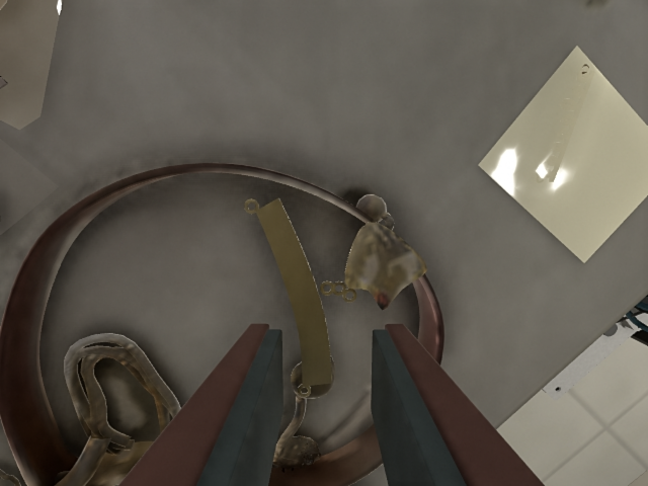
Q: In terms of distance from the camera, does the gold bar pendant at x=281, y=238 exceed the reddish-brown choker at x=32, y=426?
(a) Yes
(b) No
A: (b)
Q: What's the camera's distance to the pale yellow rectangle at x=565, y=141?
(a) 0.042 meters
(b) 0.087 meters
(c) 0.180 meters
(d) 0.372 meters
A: (b)
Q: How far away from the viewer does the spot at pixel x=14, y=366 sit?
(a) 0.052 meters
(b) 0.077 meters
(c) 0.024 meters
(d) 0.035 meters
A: (b)
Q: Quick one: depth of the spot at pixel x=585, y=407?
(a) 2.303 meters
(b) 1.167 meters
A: (b)
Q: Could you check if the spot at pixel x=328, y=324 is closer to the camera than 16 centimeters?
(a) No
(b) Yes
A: (b)
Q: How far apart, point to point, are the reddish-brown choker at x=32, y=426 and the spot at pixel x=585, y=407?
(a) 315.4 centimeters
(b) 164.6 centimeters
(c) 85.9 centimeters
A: (b)
